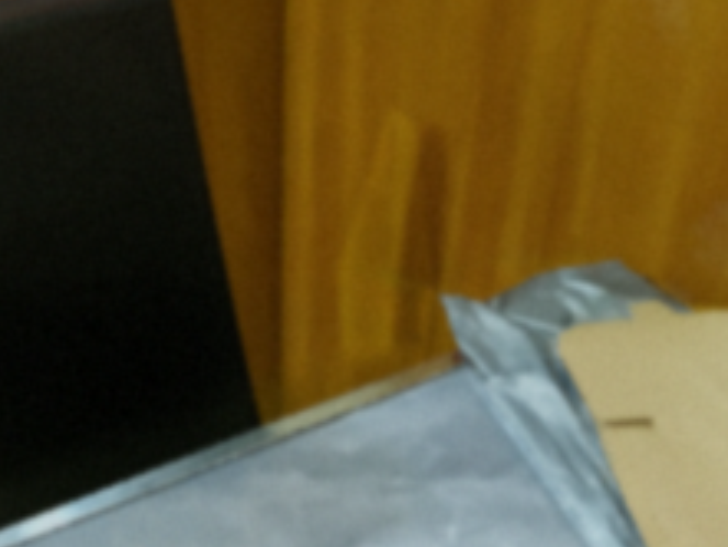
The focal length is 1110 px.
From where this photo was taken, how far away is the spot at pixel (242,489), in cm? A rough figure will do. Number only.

70

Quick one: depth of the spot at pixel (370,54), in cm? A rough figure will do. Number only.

117

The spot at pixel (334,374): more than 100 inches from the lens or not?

No.

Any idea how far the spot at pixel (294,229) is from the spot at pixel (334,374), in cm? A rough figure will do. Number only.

20

